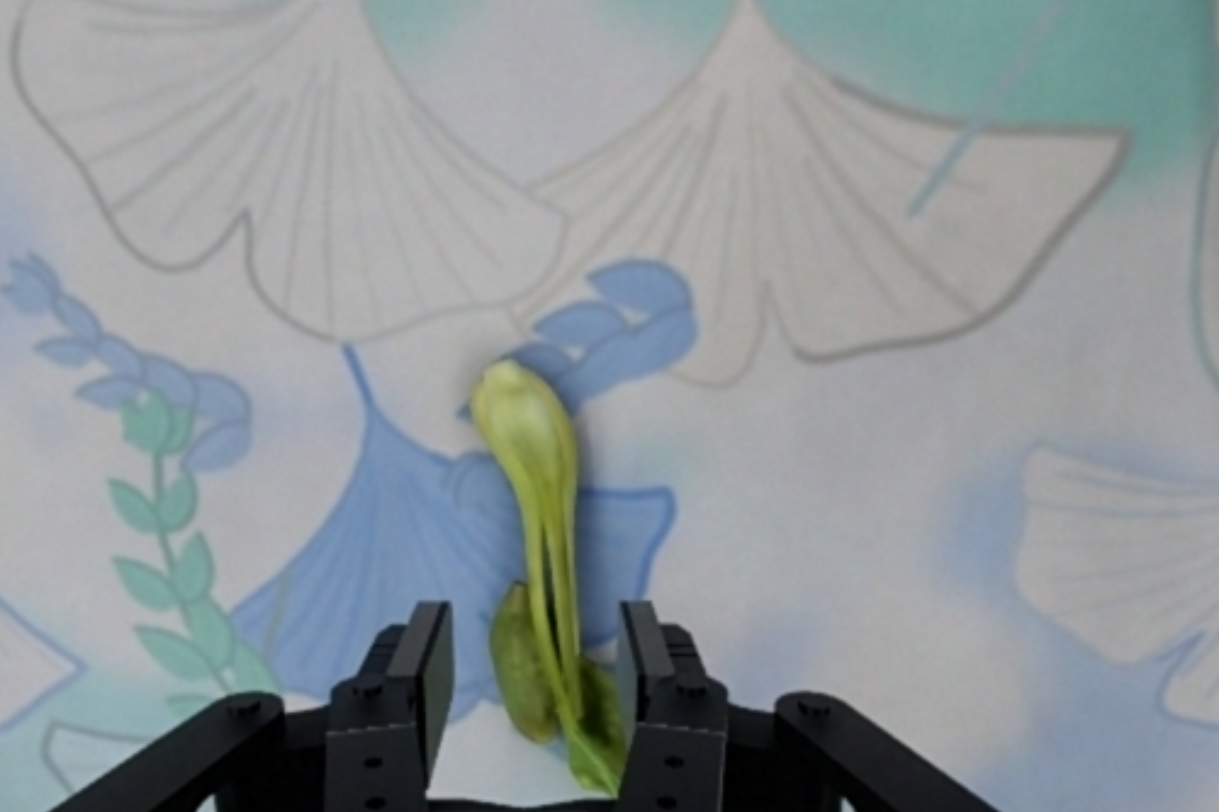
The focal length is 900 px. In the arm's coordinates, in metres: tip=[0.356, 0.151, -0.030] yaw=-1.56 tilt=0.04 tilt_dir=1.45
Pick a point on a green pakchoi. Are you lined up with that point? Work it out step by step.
Green pakchoi: pixel (526, 414)
Going straight down, the gripper lands at: (548, 560)
Error right in the picture: about -0.006 m
Error up in the picture: about 0.042 m
Picture right, in the arm's axes = (cos(yaw), sin(yaw)) = (cos(-1.56), sin(-1.56)) = (0.011, -1.000)
Picture up, in the arm's axes = (-sin(yaw), cos(yaw)) = (1.000, 0.011)
Move = error right * picture right + error up * picture up = -0.006 * (0.011, -1.000) + 0.042 * (1.000, 0.011) = (0.042, 0.006) m
Goal = tip + move = (0.356, 0.151) + (0.042, 0.006) = (0.398, 0.157) m
Length of the move = sqrt(0.042^2 + 0.006^2) = 0.042 m
Lined up (within 0.02 m)? 0.042 >= 0.02, so no
